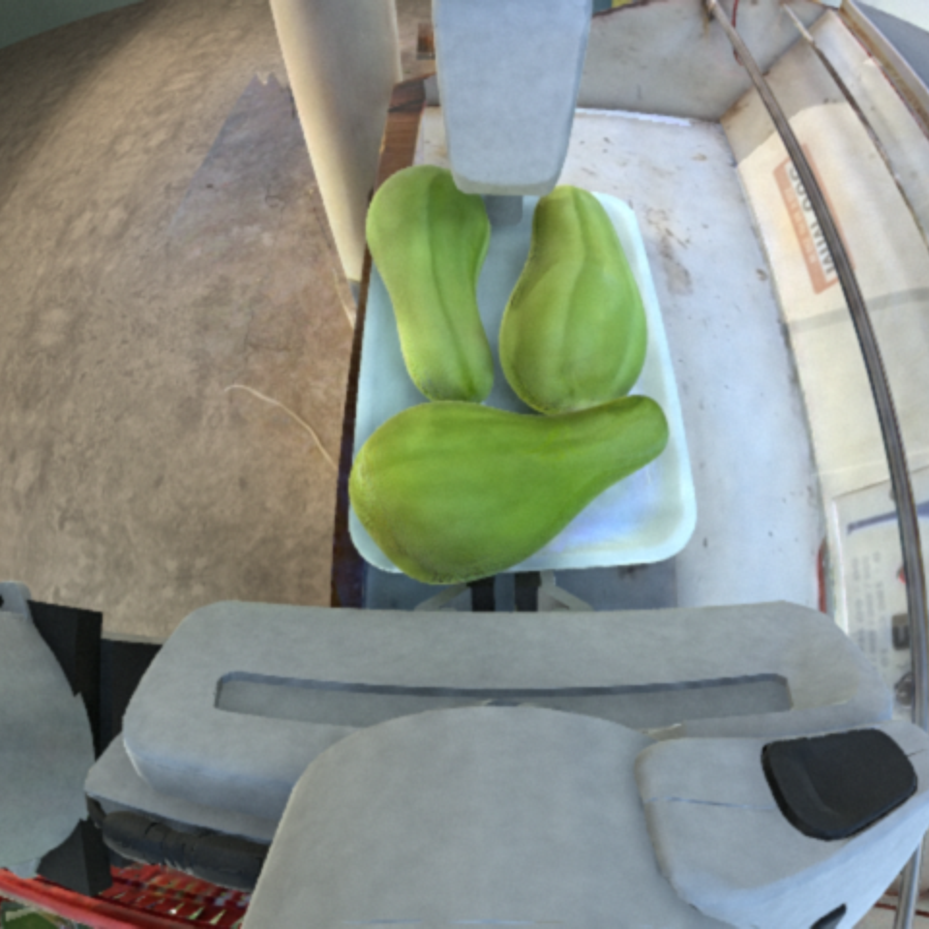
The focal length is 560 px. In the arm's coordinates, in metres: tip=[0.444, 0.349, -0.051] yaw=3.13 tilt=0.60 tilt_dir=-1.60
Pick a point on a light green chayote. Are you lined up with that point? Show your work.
Light green chayote: pixel (417, 271)
Going straight down, the gripper lands at: (504, 589)
Gap right in the image ~ -0.036 m
Gap up in the image ~ 0.121 m
Image right, in the arm's axes = (cos(yaw), sin(yaw)) = (cos(3.13), sin(3.13)) = (-1.000, 0.012)
Image up, in the arm's axes = (-sin(yaw), cos(yaw)) = (-0.012, -1.000)
Move = gap right * image right + gap up * image up = -0.036 * (-1.000, 0.012) + 0.121 * (-0.012, -1.000) = (0.035, -0.121) m
Goal = tip + move = (0.444, 0.349) + (0.035, -0.121) = (0.479, 0.228) m
Length of the move = sqrt(0.035**2 + (-0.121)**2) = 0.126 m
Lined up (within 0.02 m)? 0.126 >= 0.02, so no
